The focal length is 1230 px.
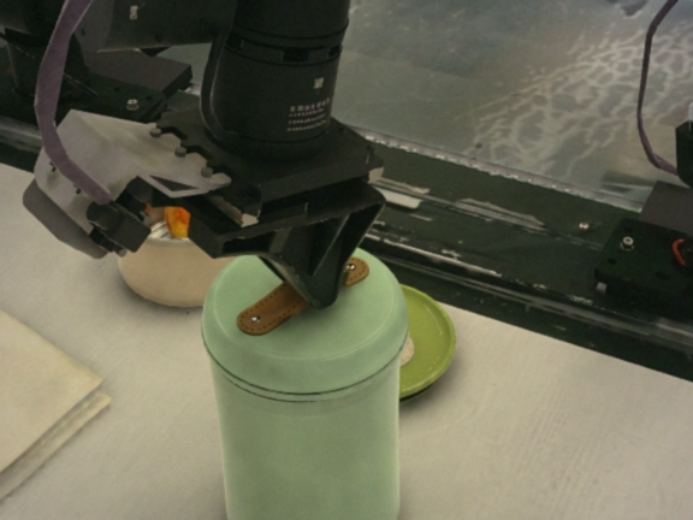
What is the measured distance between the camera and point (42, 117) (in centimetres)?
42.1

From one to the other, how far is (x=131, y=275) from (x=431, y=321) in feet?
0.724

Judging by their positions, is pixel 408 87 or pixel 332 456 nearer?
pixel 332 456

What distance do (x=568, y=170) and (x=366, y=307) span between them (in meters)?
0.419

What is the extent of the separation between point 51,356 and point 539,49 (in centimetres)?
56.5

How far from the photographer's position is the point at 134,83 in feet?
3.626

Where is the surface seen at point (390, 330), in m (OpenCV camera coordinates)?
(0.023, 0.036, 0.634)

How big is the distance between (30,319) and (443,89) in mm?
433

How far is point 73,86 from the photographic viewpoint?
3.521 ft

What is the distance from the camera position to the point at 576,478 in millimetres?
773

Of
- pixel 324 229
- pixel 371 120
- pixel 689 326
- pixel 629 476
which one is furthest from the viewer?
pixel 371 120

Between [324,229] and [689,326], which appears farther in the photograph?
[689,326]

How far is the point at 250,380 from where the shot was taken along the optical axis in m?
0.624

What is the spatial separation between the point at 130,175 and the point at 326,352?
16.2 centimetres

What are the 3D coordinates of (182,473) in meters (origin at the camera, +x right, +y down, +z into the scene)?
(-0.104, 0.136, 0.781)

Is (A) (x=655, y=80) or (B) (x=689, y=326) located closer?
(B) (x=689, y=326)

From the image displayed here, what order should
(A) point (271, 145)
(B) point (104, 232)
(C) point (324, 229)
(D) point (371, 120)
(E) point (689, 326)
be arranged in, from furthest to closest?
(D) point (371, 120) > (E) point (689, 326) > (C) point (324, 229) > (A) point (271, 145) > (B) point (104, 232)

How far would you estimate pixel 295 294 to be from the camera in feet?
2.109

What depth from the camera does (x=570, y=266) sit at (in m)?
0.925

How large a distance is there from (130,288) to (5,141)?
10.22 inches

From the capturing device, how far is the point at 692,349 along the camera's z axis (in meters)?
0.885

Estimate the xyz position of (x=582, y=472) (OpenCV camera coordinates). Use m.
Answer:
(0.148, 0.133, 0.777)

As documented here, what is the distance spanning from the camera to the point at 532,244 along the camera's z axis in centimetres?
94.6
